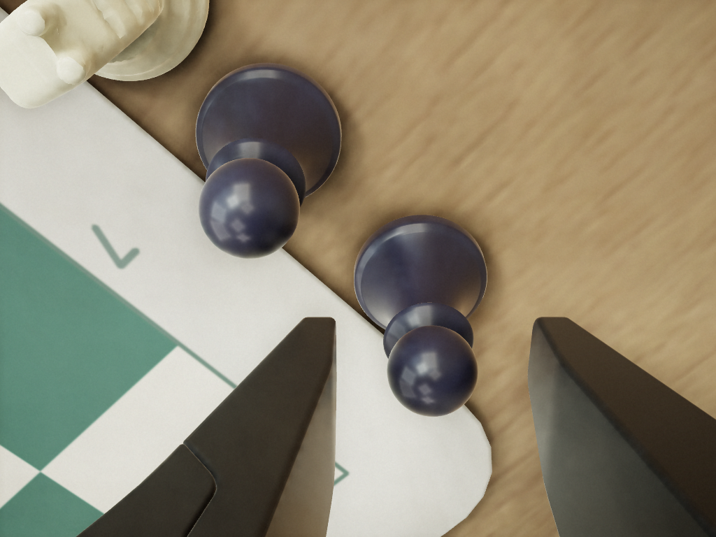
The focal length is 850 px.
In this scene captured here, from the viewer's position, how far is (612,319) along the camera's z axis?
0.139 metres

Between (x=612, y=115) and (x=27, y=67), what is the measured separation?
7.9 centimetres

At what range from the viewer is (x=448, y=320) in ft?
0.368

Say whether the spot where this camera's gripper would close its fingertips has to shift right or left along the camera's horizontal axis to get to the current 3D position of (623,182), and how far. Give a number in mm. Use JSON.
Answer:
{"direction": "right", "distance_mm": 30}

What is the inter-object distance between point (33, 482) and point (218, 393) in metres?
0.040

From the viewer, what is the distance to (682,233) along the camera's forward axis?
0.431ft

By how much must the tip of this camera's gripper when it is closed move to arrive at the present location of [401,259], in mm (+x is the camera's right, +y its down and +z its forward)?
(-4, -12, 11)

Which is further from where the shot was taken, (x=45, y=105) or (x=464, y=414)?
(x=464, y=414)

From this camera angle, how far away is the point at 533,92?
4.76 inches

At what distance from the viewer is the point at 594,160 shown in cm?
12.6

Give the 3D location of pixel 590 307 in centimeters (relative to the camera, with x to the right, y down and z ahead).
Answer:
(3.8, 0.6, 13.8)

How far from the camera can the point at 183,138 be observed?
12.4cm

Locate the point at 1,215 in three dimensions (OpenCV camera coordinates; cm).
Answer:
(-5.4, -0.8, 12.8)

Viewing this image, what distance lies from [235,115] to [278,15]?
1.6cm

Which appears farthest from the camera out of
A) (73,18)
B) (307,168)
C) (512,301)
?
(512,301)

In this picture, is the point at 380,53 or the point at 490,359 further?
the point at 490,359

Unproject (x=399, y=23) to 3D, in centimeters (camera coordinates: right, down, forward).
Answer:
(0.6, -3.4, 11.6)

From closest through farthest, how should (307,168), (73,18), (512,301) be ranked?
(73,18)
(307,168)
(512,301)

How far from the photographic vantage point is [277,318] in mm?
136

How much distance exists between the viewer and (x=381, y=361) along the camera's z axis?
140 mm

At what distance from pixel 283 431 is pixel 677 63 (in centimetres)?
7.9

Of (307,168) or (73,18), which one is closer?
(73,18)

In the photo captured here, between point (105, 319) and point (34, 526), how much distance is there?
1.95 inches

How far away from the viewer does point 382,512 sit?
15.6 centimetres

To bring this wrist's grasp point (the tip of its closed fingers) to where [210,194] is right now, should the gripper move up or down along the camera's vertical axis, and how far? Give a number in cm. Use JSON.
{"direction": "up", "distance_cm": 1.9}

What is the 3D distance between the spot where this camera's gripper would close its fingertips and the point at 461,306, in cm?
1.4
